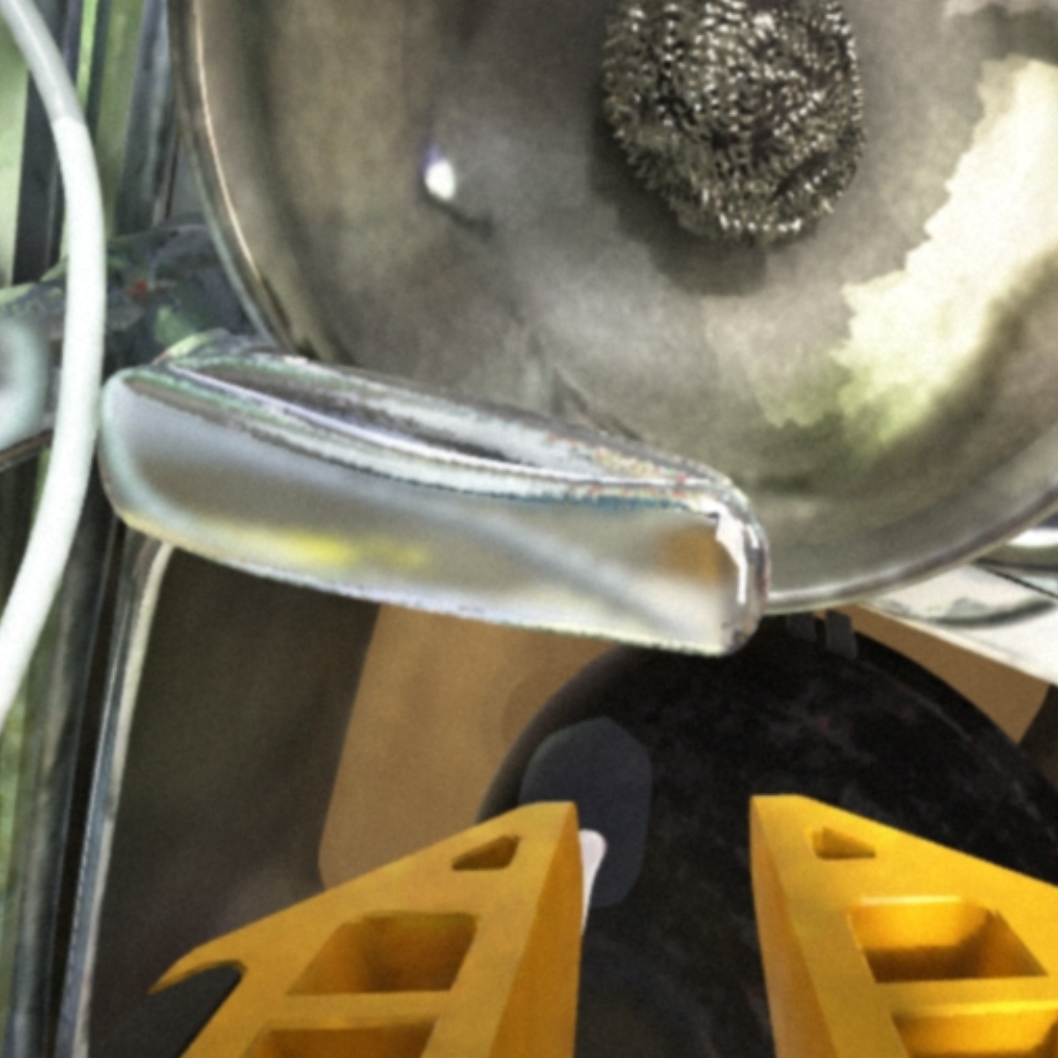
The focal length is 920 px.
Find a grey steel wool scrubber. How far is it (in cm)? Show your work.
Pixel: (742, 63)
Edge pixels: (626, 149), (848, 22)
Size in the image = sqrt((848 - 626)^2 + (149 - 22)^2) = 256 px
True size ≈ 5.0 cm
Depth = focal length * true size / size in the image = 920 * 5.0 / 256 = 18.0 cm
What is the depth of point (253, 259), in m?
0.172
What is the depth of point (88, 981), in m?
0.341
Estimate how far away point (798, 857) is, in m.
0.077
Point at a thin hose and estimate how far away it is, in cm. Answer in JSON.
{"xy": [28, 36], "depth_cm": 16.6}
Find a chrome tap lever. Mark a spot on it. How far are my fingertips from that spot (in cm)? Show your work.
Where the fingertips would meet: at (660, 836), depth ≈ 9.4 cm
Chrome tap lever: at (292, 511), depth ≈ 14.8 cm
Forward = object depth - fingertip depth = 14.8 - 9.4 = 5.4 cm
Right of the fingertips ≈ -5.8 cm
Down from the fingertips ≈ -3.2 cm
Distance = sqrt(forward^2 + right^2 + down^2) = sqrt(5.4^2 + (-5.8)^2 + (-3.2)^2) = 8.5 cm
